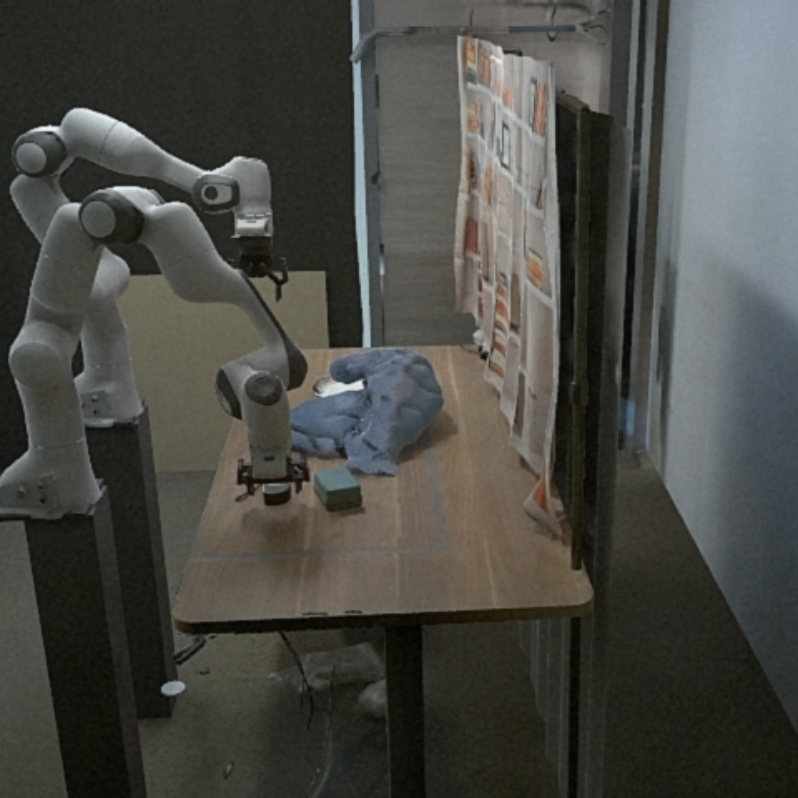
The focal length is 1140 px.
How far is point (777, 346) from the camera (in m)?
3.10
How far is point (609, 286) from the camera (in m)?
1.98
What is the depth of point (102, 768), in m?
2.56
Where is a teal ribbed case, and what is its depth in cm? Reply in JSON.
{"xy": [331, 482], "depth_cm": 234.7}
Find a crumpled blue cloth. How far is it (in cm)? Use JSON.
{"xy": [386, 399], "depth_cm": 260.6}
